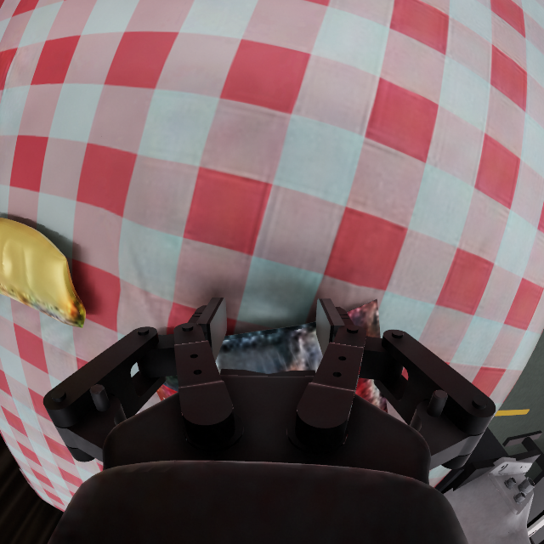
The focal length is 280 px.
Input: Range to pixel (294, 150)?
[A] 7 cm
[B] 2 cm
[C] 14 cm
[D] 4 cm
Output: C
Input: How far apart are pixel (294, 150) and the gold snack bag near (25, 270) in real space, point to point?
[A] 7 cm
[B] 19 cm
[C] 4 cm
[D] 12 cm
Output: B
Input: How far from the camera would you say pixel (318, 204) is?
[A] 15 cm
[B] 28 cm
Output: A
Input: what's the real distance pixel (344, 358) to pixel (358, 141)
[A] 11 cm
[B] 21 cm
Output: A
